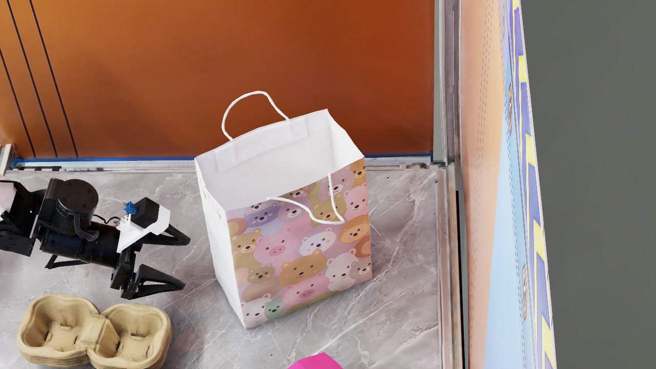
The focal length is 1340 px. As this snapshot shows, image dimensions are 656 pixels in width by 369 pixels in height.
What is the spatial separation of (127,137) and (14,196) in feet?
1.290

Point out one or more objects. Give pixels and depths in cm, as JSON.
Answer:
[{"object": "paper bag", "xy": [305, 233], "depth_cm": 187.0}]

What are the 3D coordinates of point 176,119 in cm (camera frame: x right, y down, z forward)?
(-24.8, -10.7, 218.8)

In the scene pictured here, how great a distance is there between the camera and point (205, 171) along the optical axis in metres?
1.867

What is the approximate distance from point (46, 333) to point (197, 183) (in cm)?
36.9

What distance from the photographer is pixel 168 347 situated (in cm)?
195.9

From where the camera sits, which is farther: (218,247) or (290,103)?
(290,103)

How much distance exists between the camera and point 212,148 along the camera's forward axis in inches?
88.18

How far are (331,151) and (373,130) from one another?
250mm

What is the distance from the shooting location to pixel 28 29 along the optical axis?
6.732ft

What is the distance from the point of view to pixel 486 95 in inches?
59.87

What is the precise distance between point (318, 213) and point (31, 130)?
62.1cm

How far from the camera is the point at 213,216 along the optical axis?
6.122ft

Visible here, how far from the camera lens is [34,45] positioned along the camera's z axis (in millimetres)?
2076

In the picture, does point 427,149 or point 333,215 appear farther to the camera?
point 427,149

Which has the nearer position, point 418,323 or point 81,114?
point 418,323

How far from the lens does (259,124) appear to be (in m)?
2.189

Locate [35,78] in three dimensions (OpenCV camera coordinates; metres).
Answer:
(-0.467, -0.170, 2.131)
